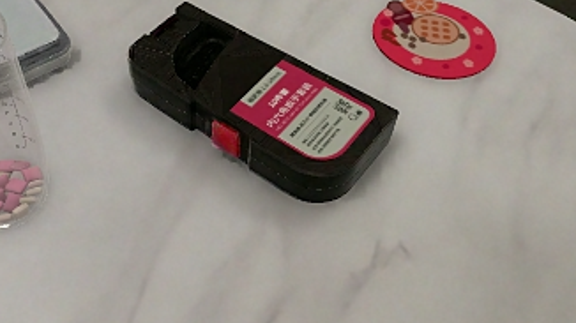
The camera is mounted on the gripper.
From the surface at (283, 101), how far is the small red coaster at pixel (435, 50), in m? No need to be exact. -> 0.19
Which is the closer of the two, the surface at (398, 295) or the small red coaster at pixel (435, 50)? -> surface at (398, 295)
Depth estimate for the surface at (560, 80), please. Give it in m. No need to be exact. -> 0.54
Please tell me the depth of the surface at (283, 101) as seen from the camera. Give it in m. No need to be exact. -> 0.44
